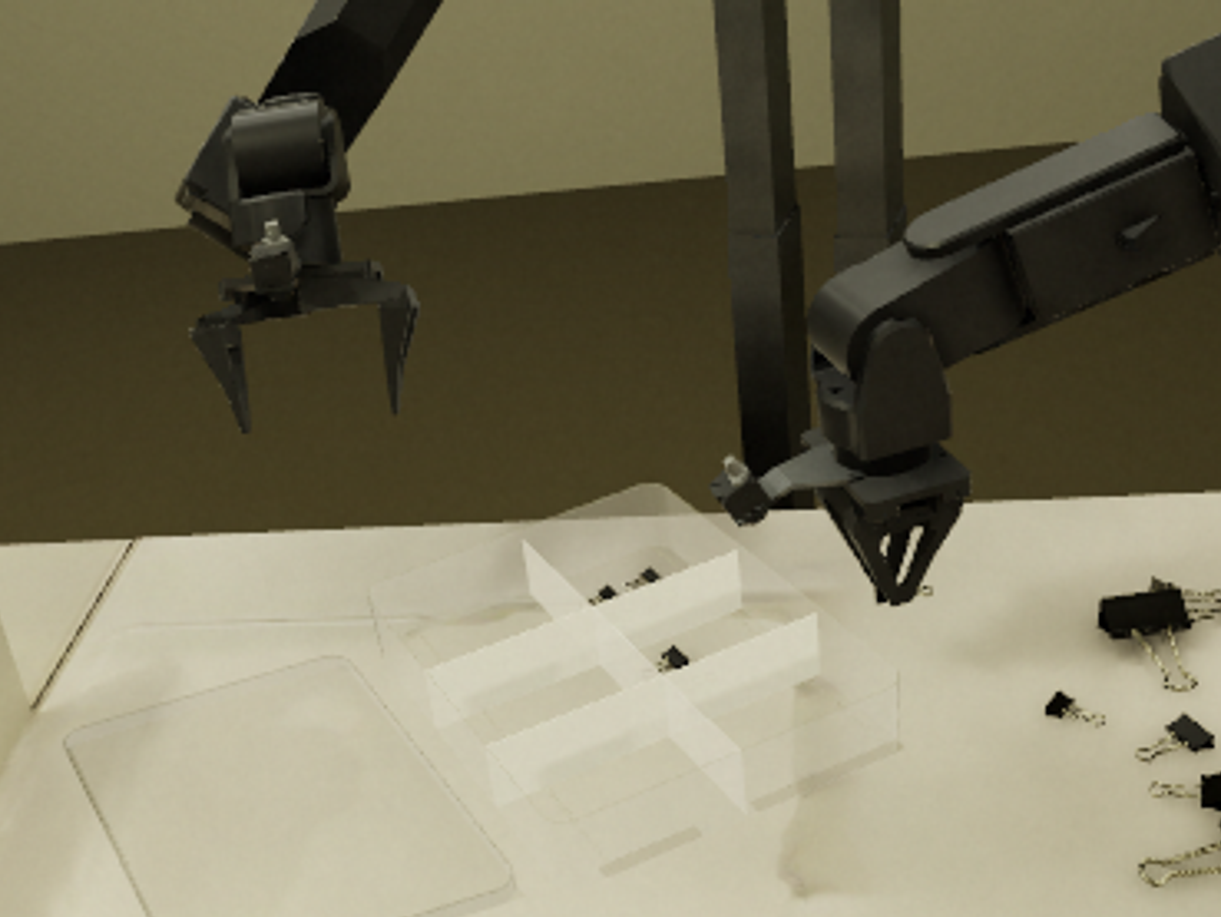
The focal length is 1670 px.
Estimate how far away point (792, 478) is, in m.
0.994
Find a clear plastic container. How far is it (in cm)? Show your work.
Location: (809, 693)
Opposite edges: (452, 747), (804, 596)
Size in the image = sqrt((804 - 452)^2 + (747 - 596)^2) = 383 px
Real size ≈ 25.7 cm
Distance from the camera = focal length * real size / size in the image = 1670 * 25.7 / 383 = 112.1 cm
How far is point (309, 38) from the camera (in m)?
1.328
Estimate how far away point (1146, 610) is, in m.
1.082
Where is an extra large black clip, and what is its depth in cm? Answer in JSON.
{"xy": [1169, 604], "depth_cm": 108.2}
